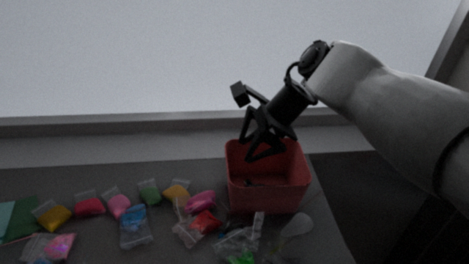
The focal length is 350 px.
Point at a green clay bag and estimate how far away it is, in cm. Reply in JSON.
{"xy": [152, 198], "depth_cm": 75.7}
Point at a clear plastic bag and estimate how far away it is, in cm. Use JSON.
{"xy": [241, 249], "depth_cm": 67.4}
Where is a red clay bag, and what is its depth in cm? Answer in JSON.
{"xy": [206, 221], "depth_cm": 71.0}
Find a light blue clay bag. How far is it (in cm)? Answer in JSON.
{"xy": [133, 229], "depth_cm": 69.7}
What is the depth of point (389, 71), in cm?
42.3
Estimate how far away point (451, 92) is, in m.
0.34
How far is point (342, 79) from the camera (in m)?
0.47
